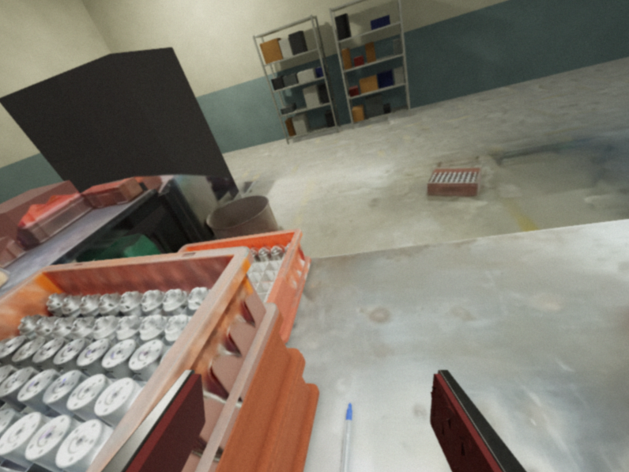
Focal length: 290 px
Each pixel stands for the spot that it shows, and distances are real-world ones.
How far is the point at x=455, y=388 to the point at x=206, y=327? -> Around 26.2 cm, point to point.
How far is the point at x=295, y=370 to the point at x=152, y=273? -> Around 28.0 cm, point to point.
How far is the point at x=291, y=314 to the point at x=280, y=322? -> Around 32.0 cm, point to point.
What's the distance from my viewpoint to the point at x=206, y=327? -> About 29.8 cm.
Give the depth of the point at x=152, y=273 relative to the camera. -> About 45.2 cm.
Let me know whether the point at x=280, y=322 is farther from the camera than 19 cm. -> Yes.
